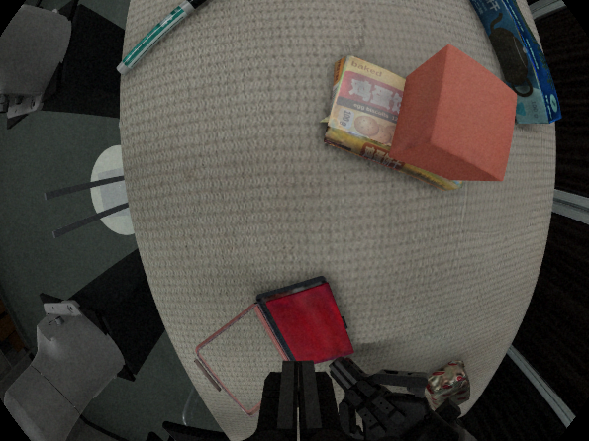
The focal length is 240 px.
### Please report the distance between the lens and the salmon pink cube @ [430, 131]. I need it in meters. Number only.
0.121

### please estimate depth for the yellow snack box @ [352, 119]
I need it in meters. Number only.
0.185

### The blue cookie box @ [536, 106] is how far from the camera (meters)? Number only.
0.148

### What's the additional depth of the spot at [89, 326] compared with the black marker cap @ [194, 0] (meters)? Number only.
0.108

### Estimate the camera's range to the spot at [97, 362]. I need it in meters. Number only.
0.235

### distance from the black marker cap @ [194, 0] to the yellow snack box @ [352, 119] (meters)? Number only.
0.204

### How far away from the viewer does the spot at [351, 91] sit (meters)? Number only.
0.178

